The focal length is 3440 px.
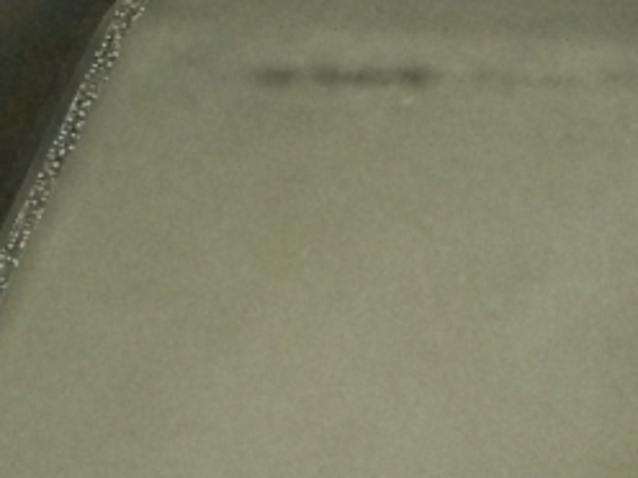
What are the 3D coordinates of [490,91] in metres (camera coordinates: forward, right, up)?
(0.340, 0.017, 0.015)

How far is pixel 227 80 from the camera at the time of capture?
1.171ft

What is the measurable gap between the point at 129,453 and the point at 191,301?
0.69 inches

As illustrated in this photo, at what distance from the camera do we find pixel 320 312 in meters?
0.331

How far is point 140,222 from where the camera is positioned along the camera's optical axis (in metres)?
0.350

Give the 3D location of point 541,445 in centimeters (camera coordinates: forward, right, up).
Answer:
(31.1, 2.0, -1.9)

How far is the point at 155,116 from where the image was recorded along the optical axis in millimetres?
358

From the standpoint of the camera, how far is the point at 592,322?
31.7 centimetres

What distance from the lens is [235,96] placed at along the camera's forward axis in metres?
0.355

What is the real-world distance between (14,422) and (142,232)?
24mm

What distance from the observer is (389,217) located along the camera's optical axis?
33.5cm

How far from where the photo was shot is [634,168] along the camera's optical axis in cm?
32.6

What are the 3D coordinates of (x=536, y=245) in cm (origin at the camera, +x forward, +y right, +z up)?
(32.5, 2.1, -0.1)

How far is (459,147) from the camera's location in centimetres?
33.7
